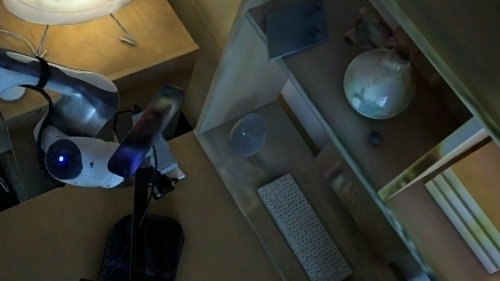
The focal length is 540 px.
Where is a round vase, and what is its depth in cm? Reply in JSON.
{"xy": [390, 88], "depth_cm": 81.7}
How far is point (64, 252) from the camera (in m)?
1.13
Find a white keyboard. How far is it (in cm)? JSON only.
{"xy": [303, 218], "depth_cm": 128.3}
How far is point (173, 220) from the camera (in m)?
1.19
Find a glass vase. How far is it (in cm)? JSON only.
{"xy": [240, 136], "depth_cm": 124.6}
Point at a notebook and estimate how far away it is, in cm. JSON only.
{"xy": [292, 38], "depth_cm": 92.5}
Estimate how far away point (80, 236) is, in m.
1.16
